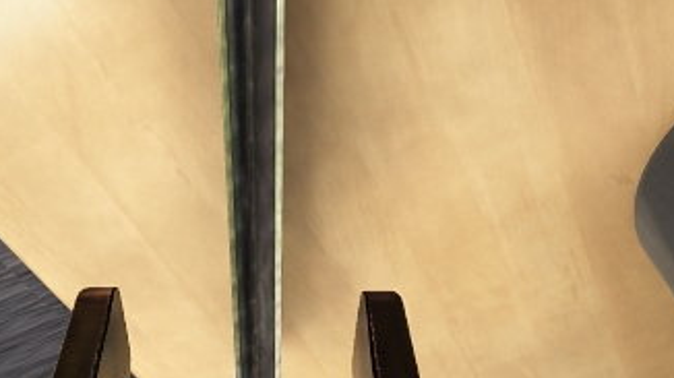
Input: left or right for the point at (542,46)
Output: Right
Input: Project the fingertip-to-point at (542,46) vector onto the approach axis: how long is it?
Output: 9.4 cm
Input: In a straight line, how far is the point at (424,3) from the fingertips?
Output: 10.9 cm
